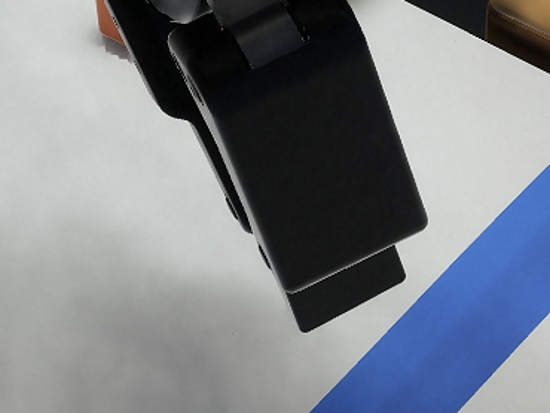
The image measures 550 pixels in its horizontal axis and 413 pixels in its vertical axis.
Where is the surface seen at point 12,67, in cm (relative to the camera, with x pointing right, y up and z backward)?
(-5.7, 3.0, -82.3)

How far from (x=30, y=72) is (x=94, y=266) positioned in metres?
0.058

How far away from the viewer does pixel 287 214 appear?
2.044ft

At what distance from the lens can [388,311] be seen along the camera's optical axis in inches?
30.48

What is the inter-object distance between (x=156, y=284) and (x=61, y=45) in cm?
7.2

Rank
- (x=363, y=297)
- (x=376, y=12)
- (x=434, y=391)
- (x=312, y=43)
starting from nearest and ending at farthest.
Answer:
(x=312, y=43) < (x=363, y=297) < (x=434, y=391) < (x=376, y=12)

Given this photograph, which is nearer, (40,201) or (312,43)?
(312,43)

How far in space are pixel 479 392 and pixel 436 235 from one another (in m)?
0.043

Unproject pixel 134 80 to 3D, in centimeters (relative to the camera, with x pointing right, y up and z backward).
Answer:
(-3.0, 2.7, -81.9)

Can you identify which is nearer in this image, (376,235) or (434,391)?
(376,235)

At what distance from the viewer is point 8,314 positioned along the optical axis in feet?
2.545

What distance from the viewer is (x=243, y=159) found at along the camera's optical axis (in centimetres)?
60.8

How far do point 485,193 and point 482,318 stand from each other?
3.4 cm

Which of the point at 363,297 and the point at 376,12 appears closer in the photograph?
the point at 363,297

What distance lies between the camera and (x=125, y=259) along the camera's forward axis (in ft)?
2.576

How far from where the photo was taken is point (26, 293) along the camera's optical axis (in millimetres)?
779

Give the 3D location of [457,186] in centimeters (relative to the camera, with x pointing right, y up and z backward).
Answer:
(3.8, 0.4, -79.7)

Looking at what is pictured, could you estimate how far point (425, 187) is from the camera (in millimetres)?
797

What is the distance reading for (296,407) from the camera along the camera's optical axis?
0.758 metres

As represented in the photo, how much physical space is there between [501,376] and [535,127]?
0.069 metres

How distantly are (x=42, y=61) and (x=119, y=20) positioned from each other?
0.606 feet

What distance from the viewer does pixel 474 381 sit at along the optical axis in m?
0.761

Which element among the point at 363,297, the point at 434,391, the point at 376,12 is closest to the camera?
the point at 363,297
